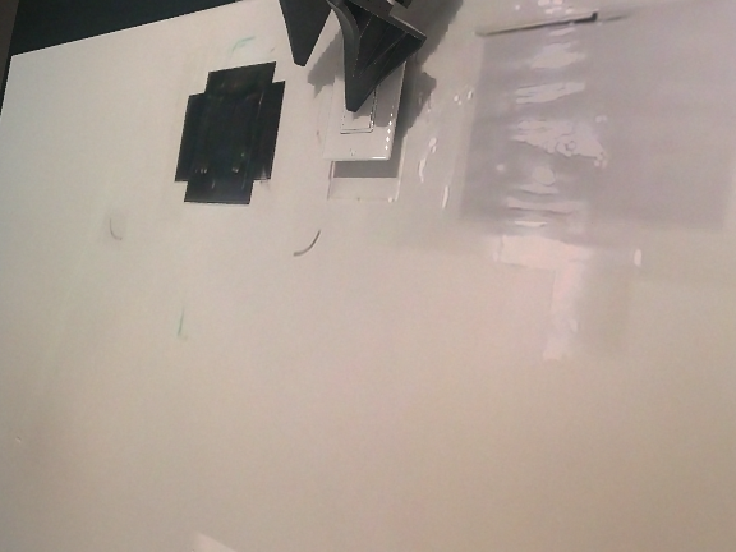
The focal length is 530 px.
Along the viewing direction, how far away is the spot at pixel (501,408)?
around 15.1in
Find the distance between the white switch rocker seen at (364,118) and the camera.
around 17.2in
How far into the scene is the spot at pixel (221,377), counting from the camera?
around 20.5in
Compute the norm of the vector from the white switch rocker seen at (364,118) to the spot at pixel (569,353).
around 9.4in
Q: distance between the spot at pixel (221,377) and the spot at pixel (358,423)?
around 6.4in
